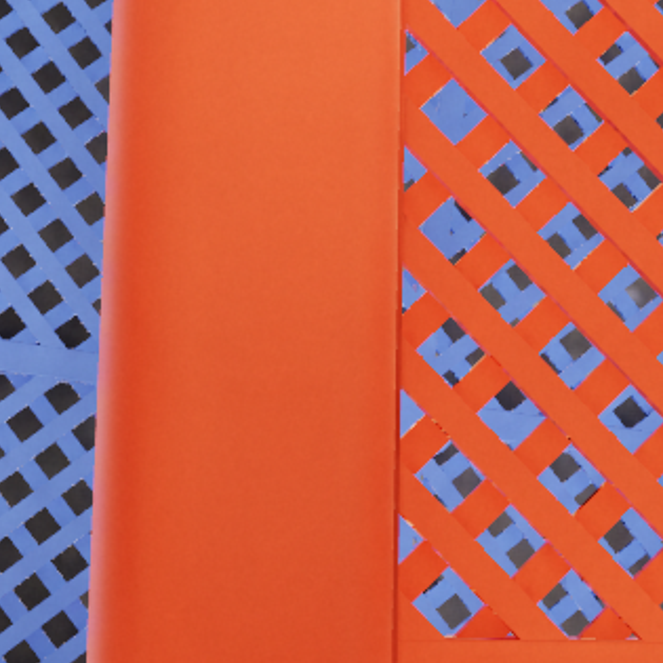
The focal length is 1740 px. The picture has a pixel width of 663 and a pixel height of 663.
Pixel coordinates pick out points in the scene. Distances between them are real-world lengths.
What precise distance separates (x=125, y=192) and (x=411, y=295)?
25.8cm

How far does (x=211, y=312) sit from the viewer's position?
0.252ft

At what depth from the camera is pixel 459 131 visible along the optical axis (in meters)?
0.342

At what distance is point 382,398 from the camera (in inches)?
3.06

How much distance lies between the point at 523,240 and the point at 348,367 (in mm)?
96

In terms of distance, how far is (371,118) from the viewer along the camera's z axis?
7.9 cm

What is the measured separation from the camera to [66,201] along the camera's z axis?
33.1 centimetres

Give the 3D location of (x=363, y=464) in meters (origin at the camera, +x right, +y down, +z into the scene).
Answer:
(0.001, 0.006, 0.077)

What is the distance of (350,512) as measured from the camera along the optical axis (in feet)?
0.250

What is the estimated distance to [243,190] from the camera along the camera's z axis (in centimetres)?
7.8

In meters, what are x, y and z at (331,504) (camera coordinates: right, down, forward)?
(0.000, 0.008, 0.076)

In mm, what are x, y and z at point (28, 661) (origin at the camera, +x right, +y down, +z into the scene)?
(-57, 62, 328)

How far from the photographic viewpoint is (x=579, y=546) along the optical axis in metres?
0.168

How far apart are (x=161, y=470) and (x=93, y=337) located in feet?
0.836

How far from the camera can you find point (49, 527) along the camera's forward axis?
0.331 meters
